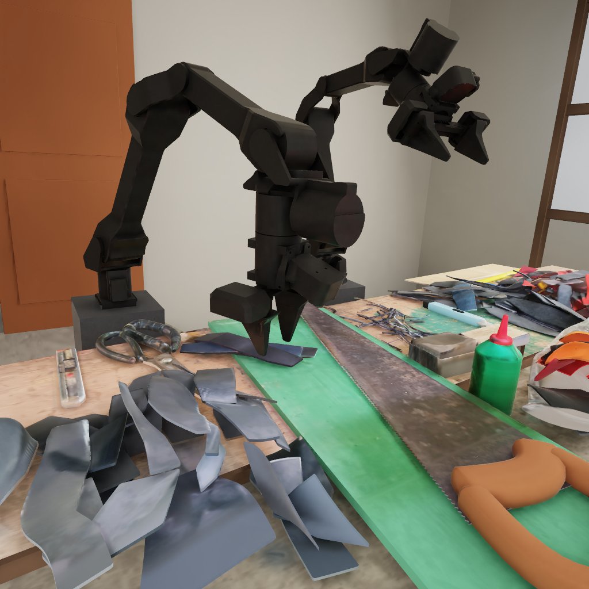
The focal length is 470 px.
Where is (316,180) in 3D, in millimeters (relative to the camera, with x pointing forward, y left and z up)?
(497, -24, 121)

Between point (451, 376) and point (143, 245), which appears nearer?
point (451, 376)

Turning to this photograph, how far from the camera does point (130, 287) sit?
85.4 cm

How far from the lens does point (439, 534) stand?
0.34 metres

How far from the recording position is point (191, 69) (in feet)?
1.92

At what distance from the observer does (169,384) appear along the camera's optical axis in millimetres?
421

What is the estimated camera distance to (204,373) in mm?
482

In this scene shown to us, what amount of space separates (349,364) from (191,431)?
0.31 metres

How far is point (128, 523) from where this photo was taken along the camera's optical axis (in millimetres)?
286

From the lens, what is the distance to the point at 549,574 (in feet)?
0.93

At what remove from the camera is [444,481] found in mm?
386

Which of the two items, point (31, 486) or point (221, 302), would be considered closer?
point (31, 486)

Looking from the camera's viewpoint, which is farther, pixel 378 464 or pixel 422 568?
pixel 378 464

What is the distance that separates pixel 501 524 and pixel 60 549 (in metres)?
0.28

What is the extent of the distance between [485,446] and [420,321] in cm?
39.9

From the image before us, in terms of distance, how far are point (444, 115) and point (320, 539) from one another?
66.7cm

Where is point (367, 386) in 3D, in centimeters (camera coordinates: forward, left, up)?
(54.9, -8.6, -10.9)
